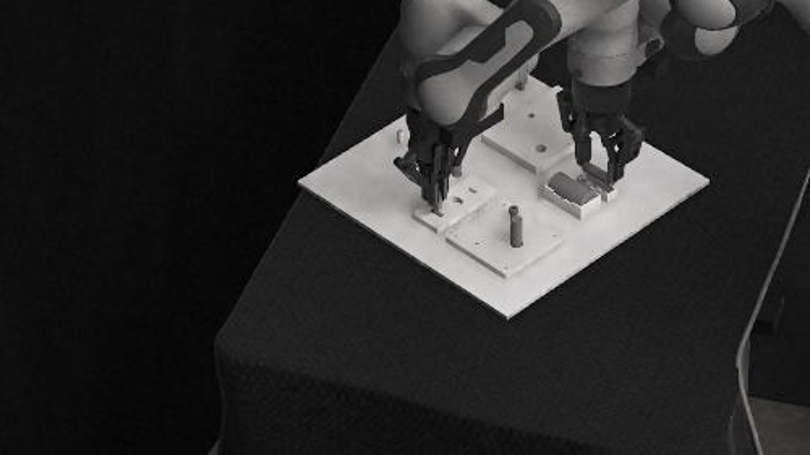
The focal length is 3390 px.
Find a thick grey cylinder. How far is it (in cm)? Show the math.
Position in the image: (574, 191)
Opposite edges: (551, 178), (589, 201)
Span in the image = √((589 - 551)² + (201 - 178)²) = 44 px
Physical span ≈ 6.1 cm
Distance from the camera = focal length × physical span / span in the image = 3390 × 6.1 / 44 = 470.0 cm
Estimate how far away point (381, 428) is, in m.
4.208
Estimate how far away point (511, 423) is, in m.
4.112
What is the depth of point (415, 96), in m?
4.248
